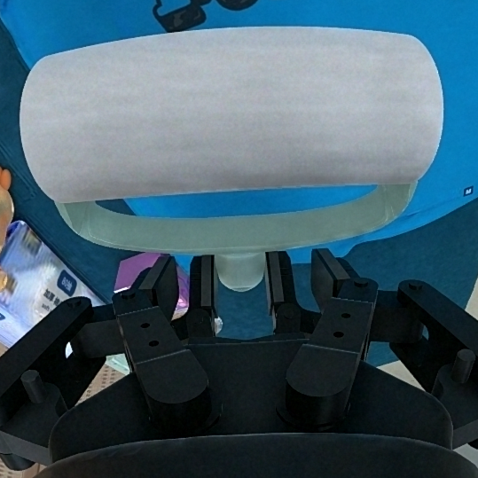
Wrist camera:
Q: How far off is the spot at pixel (449,19) from the hand's fingertips? (in centimetres)
A: roughly 26.2 cm
